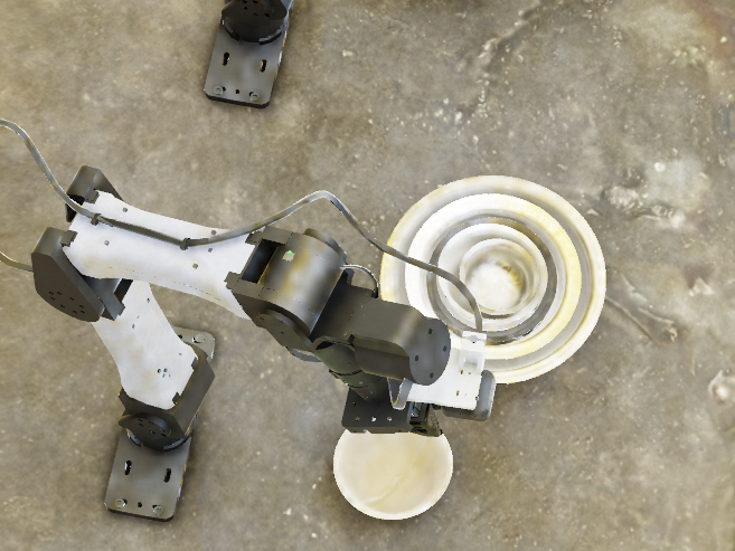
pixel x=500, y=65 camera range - 3.1 m
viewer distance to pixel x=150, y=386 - 2.7 m
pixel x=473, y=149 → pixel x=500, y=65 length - 0.1 m
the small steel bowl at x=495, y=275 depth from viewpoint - 2.9 m
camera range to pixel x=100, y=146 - 3.0 m
